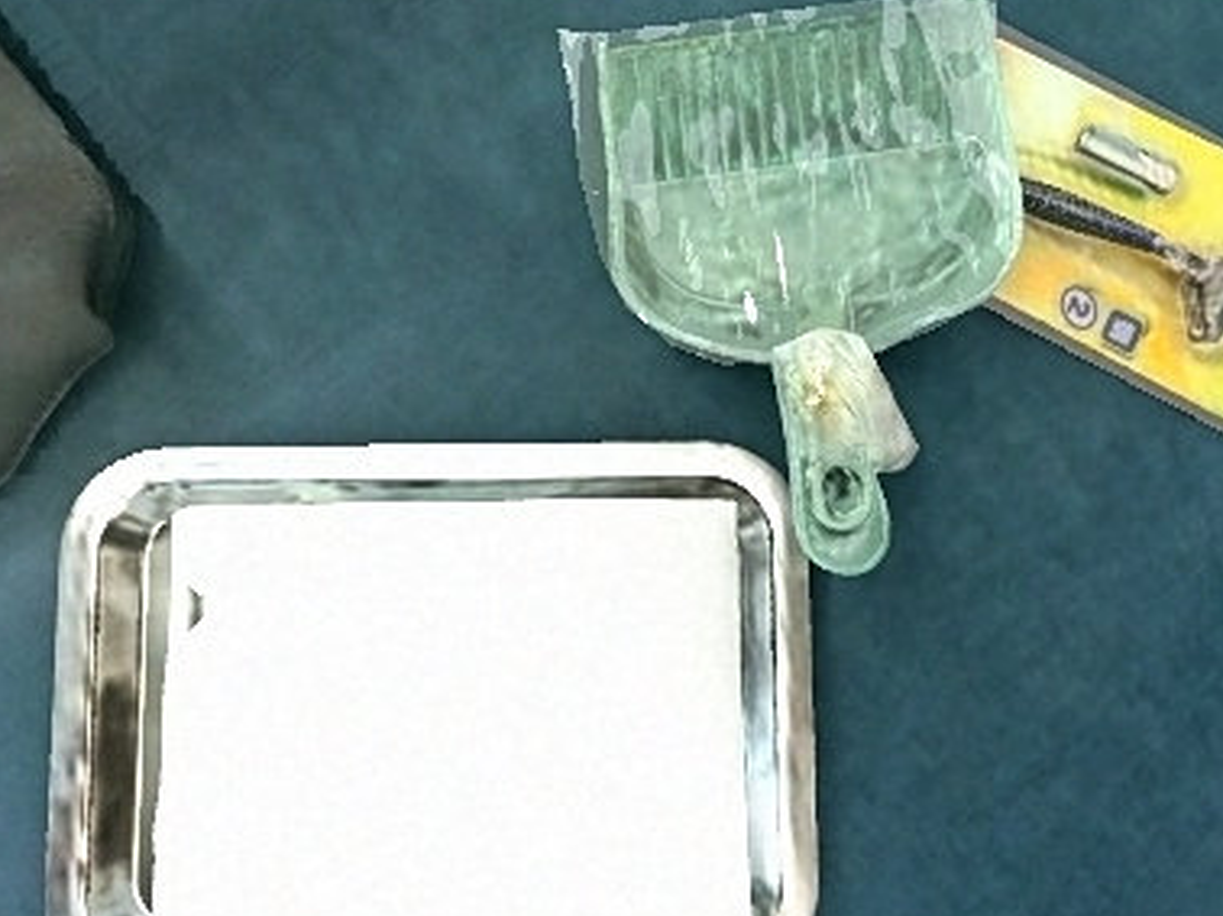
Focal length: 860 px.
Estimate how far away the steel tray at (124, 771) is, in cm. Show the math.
Physical span ≈ 26.0 cm
Edge pixels: (52, 733), (811, 723)
Apparent span = √((811 − 52)² + (733 − 723)²) = 759 px
Distance from the camera = focal length × physical span ÷ apparent span = 860 × 26.0 ÷ 759 = 29.5 cm
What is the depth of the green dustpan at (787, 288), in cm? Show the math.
Physical span ≈ 12.5 cm
Edge pixels: (637, 314), (1018, 250)
Apparent span = √((1018 − 637)² + (314 − 250)²) = 386 px
Distance from the camera = focal length × physical span ÷ apparent span = 860 × 12.5 ÷ 386 = 27.8 cm
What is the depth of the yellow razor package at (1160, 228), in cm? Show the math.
Physical span ≈ 10.3 cm
Edge pixels: (1091, 361), (1211, 133)
Apparent span = √((1211 − 1091)² + (361 − 133)²) = 258 px
Distance from the camera = focal length × physical span ÷ apparent span = 860 × 10.3 ÷ 258 = 34.3 cm
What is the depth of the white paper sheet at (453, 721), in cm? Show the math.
Physical span ≈ 20.6 cm
Edge pixels: (162, 721), (744, 721)
Apparent span = 744 − 162 = 582 px
Distance from the camera = focal length × physical span ÷ apparent span = 860 × 20.6 ÷ 582 = 30.4 cm
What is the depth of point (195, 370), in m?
0.317
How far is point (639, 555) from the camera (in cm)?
30.5
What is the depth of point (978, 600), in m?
0.317
